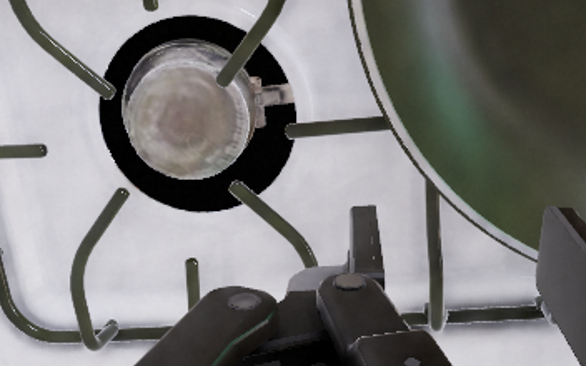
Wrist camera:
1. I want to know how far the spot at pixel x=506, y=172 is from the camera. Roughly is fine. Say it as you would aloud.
Twenty-eight centimetres
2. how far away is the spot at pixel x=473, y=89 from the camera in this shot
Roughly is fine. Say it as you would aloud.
Twenty-nine centimetres
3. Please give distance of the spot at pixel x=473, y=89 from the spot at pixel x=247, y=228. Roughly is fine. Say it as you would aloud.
Fifteen centimetres
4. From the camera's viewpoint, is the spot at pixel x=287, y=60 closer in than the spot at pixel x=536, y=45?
No
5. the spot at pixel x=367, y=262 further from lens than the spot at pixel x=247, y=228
No
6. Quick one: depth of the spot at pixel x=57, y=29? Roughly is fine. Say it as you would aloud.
Thirty-six centimetres
